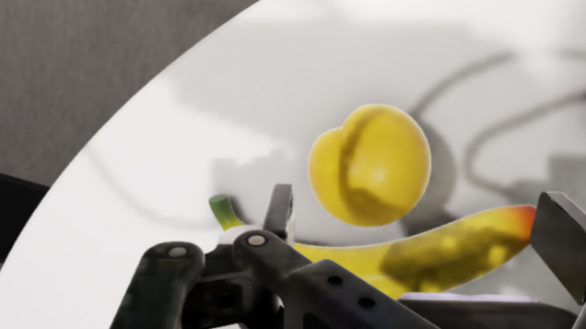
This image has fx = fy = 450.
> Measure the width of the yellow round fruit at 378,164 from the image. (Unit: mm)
60 mm
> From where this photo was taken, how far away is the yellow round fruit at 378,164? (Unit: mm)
200 mm
